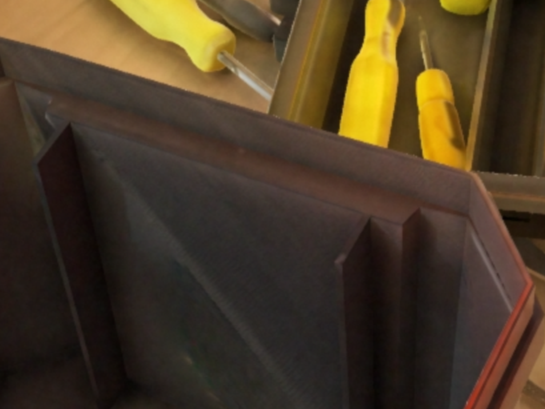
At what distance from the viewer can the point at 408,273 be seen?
0.436m

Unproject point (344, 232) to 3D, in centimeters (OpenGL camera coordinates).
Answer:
(2.0, -0.8, -43.1)

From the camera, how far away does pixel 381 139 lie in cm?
54.8

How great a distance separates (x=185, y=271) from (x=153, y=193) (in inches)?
1.29

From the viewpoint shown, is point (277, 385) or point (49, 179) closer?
point (49, 179)

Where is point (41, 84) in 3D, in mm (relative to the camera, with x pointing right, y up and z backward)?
(-70, 36, -466)

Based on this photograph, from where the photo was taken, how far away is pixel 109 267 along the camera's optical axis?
0.500 metres

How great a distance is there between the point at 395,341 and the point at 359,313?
0.074 feet

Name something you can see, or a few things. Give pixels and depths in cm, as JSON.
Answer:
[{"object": "small yellow-orange screwdriver", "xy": [436, 123], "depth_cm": 55.3}]

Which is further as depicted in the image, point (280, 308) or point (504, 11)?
point (504, 11)

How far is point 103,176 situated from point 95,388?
9.3 cm

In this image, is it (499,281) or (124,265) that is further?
(124,265)

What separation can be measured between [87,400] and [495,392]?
20.7cm

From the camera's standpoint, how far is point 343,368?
44.6 cm

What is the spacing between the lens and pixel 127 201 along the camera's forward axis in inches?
18.50

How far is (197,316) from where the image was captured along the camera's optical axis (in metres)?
0.496

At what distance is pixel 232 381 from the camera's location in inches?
20.23

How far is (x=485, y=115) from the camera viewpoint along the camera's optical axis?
0.533 m
